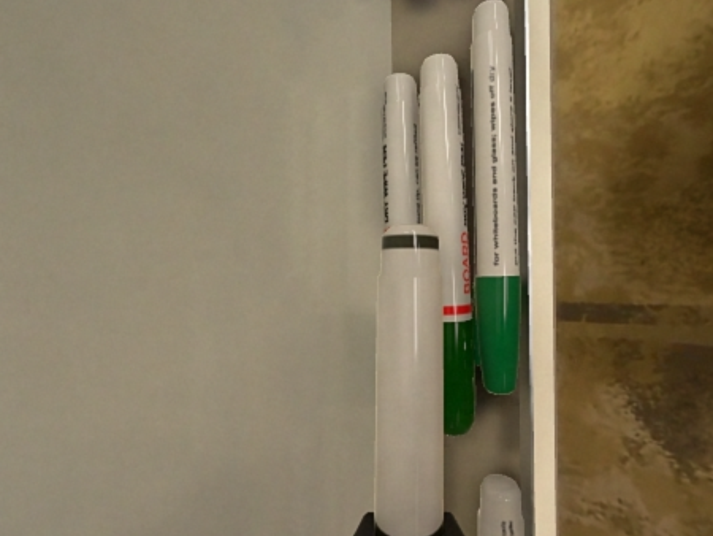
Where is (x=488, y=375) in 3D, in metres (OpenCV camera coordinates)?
(0.051, 0.038, 0.115)

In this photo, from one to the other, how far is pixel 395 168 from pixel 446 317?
0.206 feet

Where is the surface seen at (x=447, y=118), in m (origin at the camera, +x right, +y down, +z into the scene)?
(0.038, -0.056, 0.124)

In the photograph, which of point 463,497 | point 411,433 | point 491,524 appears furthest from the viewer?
point 463,497

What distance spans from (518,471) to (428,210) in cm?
10.8

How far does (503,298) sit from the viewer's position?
11.0cm

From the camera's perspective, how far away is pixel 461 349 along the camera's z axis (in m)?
0.12

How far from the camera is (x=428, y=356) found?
7.7 cm

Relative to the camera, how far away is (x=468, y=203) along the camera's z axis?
5.30 inches

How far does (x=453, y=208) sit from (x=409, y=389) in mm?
73

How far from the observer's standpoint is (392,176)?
0.14 meters

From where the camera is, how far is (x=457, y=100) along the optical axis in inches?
4.94

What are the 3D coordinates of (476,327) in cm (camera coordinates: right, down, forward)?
(4.9, 2.2, 12.1)

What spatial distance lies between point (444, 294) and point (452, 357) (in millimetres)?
24

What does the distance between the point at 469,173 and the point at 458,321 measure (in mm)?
61

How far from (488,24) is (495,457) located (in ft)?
0.53

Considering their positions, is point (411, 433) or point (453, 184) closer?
point (411, 433)

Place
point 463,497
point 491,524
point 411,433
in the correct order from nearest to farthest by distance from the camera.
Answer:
point 411,433, point 491,524, point 463,497

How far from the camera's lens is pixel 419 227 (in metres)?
0.08

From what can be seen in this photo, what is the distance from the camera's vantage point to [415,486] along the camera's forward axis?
0.248 feet

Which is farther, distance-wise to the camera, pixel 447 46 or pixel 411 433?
pixel 447 46

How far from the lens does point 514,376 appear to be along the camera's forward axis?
0.368 ft

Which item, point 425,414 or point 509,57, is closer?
point 425,414
